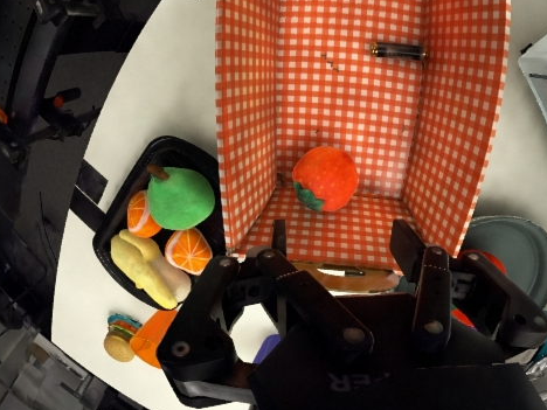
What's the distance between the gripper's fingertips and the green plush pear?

139 millimetres

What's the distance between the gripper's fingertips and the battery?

163 millimetres

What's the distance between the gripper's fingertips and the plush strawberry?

64 millimetres

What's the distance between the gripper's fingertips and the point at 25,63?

410 millimetres

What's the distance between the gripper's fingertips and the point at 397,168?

127 millimetres

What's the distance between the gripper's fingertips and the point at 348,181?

72 millimetres

